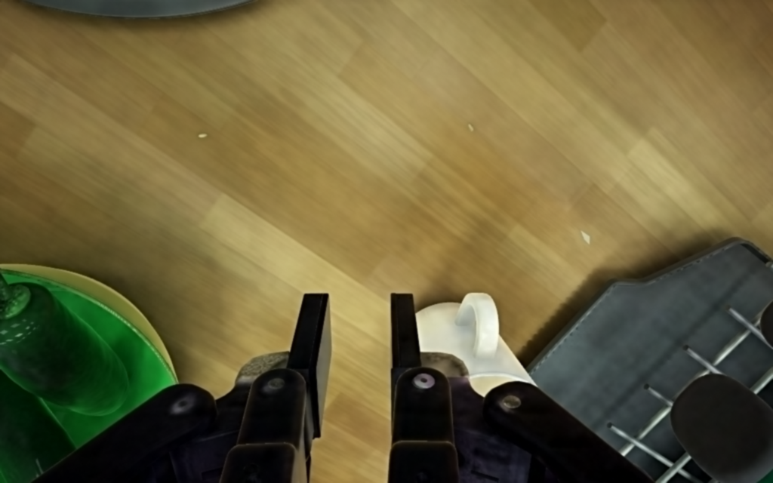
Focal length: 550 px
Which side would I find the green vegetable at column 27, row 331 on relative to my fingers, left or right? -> Should be left.
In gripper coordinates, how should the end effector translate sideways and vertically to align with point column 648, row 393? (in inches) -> Shift 6.9 inches right and 5.8 inches down.
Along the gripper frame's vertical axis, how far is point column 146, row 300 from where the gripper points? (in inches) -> It's 2.8 inches down in the gripper's frame.
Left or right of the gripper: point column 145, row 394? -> My answer: left.
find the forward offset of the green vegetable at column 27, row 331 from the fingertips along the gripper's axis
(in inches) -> The green vegetable at column 27, row 331 is 1.5 inches ahead.
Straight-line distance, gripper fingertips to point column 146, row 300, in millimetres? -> 191 millimetres in a straight line.
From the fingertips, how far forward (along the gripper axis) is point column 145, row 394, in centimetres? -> Around 10.7 centimetres forward.
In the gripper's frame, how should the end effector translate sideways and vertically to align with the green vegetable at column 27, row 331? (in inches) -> It's 5.2 inches left and 1.2 inches down.
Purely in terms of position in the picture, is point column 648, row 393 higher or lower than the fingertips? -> In the picture, point column 648, row 393 appears lower than the fingertips.
